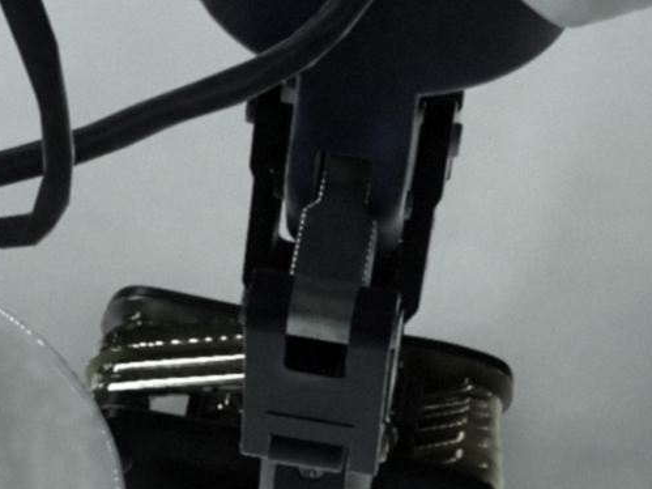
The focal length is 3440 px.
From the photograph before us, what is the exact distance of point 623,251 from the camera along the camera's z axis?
2.602 ft

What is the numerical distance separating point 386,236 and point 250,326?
0.039 metres

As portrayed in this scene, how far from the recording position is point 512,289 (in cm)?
78.0

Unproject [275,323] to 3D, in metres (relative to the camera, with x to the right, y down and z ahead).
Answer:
(-0.009, 0.014, 0.600)

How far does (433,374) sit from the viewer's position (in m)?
0.717

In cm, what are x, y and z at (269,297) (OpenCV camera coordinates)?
(-1.0, 0.9, 60.0)

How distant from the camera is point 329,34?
1.788 ft

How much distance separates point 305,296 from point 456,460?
0.335ft

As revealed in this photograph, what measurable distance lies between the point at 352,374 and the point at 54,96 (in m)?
0.146

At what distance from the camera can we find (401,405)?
27.49 inches

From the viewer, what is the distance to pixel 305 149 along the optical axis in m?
0.610

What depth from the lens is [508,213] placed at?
80.0cm

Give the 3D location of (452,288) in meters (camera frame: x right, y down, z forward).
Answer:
(0.029, 0.010, 0.779)

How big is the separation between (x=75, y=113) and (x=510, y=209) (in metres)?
0.106

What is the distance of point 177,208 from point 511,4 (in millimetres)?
208

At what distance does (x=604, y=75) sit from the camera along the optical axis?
84.2cm

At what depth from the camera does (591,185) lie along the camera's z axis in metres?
0.810
